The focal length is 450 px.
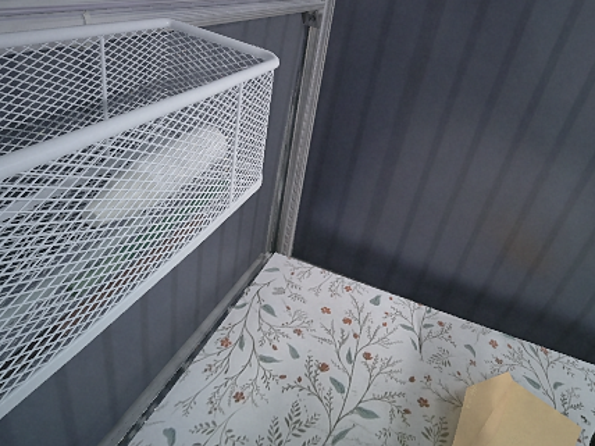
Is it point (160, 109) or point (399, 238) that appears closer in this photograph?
point (160, 109)

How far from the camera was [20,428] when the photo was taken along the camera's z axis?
1.346ft

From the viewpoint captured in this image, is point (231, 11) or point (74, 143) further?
point (231, 11)

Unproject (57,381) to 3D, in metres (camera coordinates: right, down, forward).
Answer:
(-0.215, 0.144, 0.435)

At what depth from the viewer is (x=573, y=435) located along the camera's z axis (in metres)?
0.59

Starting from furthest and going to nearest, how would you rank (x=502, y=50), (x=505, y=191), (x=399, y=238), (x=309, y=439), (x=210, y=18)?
(x=399, y=238) → (x=505, y=191) → (x=502, y=50) → (x=309, y=439) → (x=210, y=18)

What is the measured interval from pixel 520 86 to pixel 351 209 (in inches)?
13.73

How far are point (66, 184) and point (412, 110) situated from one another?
1.727 ft

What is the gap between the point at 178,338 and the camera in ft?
2.13

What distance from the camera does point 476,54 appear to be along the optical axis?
61.1 cm

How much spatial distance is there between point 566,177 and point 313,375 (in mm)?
479

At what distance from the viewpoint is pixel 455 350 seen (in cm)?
70.7

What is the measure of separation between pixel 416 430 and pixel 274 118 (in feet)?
1.61

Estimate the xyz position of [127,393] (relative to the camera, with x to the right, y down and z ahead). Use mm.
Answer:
(-202, 206, 566)

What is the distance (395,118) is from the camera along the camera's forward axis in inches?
27.68

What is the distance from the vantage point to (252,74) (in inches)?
10.50

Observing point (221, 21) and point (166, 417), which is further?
point (166, 417)

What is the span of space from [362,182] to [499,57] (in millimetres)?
297

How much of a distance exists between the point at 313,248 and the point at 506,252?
369 millimetres

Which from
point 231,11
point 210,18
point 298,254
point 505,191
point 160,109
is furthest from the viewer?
point 298,254

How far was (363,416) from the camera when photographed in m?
0.59

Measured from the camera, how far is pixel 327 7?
0.64 meters

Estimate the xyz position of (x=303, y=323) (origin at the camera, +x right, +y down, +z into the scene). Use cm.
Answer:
(1.2, 16.0, 71.5)
